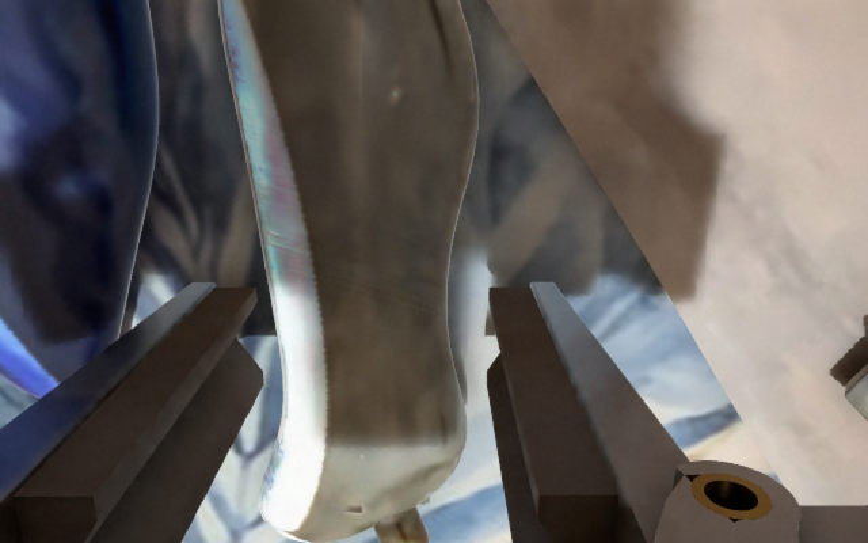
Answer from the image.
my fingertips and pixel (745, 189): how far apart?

The separation between the fingertips and pixel (745, 189) measures 2.9in.

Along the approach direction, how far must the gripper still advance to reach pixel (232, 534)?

Along where the gripper points, the separation between its tips and pixel (232, 534) is 1.0in.

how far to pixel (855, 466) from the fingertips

The Euclidean distance from the gripper fingertips to pixel (855, 466) is 4.5in.

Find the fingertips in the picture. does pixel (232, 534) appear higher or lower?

In the picture, pixel (232, 534) appears lower than the fingertips.

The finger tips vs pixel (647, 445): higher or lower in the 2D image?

The finger tips are higher in the 2D image.

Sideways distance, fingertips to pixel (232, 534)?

Measured left/right from the fingertips, pixel (232, 534) sits 1.5in to the left.

